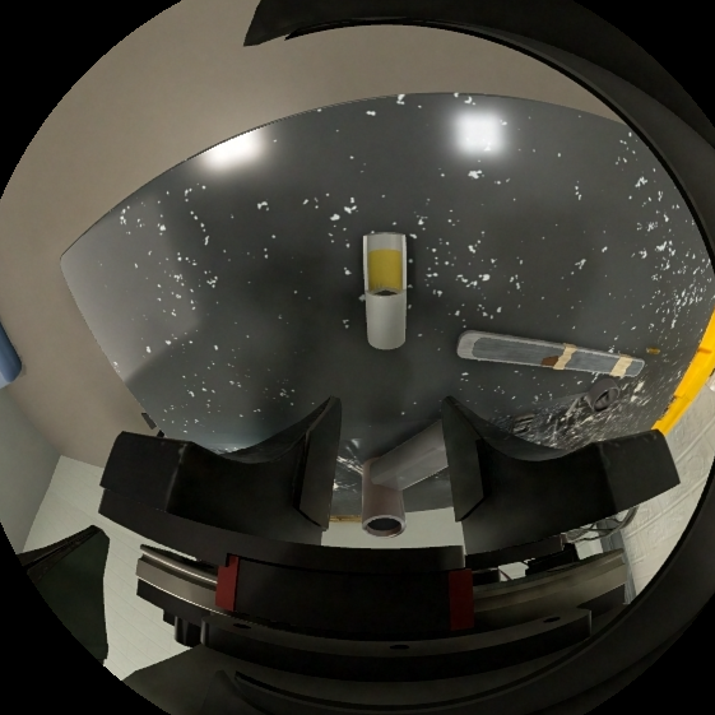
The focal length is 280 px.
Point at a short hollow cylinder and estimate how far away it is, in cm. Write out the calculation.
Location: (390, 328)
Edges: (384, 232), (384, 349)
Apparent size = 349 - 232 = 117 px
Physical size ≈ 6.1 cm
Depth = focal length * physical size / apparent size = 280 * 6.1 / 117 = 14.6 cm
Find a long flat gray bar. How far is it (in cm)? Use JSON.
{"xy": [577, 361], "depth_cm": 17.7}
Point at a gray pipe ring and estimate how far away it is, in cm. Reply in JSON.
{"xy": [603, 382], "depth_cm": 19.3}
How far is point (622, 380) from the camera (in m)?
0.198
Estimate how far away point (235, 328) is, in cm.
16.6
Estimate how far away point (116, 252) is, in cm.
12.5
